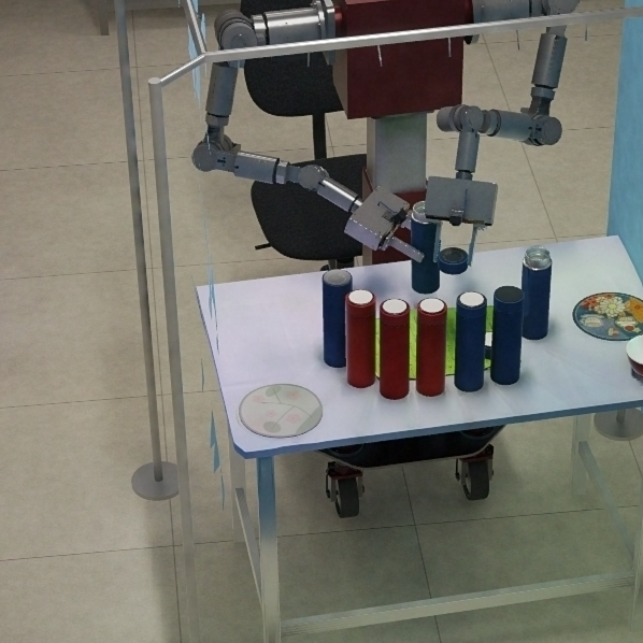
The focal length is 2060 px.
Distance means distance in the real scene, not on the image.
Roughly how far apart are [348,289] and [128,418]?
132.9 centimetres

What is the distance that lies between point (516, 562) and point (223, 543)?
72.1cm

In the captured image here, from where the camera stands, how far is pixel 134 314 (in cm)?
584.4

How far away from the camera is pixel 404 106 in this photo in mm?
4596

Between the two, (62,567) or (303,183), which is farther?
(62,567)

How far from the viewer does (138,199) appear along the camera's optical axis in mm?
4734

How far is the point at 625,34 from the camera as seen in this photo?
456.7 centimetres

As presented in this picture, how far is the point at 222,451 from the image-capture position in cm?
535.4

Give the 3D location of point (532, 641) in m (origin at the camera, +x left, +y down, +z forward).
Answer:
(-0.491, 0.743, 4.786)

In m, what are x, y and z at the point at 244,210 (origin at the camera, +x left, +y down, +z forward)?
(0.234, -0.339, 6.267)

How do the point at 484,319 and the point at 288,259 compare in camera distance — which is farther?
the point at 288,259

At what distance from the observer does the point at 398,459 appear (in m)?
4.958

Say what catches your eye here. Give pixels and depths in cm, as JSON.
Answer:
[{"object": "round printed placemat", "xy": [606, 311], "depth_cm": 456.8}, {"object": "pale round disc", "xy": [280, 400], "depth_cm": 433.1}, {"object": "open dark blue thermos", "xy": [534, 286], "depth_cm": 440.3}, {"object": "red thermos", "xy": [356, 341], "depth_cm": 428.9}]

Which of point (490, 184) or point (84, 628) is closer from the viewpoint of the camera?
point (490, 184)

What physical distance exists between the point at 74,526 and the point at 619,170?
1.608 metres

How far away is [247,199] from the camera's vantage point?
6315mm

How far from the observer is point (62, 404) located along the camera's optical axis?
5519 millimetres

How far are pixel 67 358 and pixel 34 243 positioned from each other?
587mm
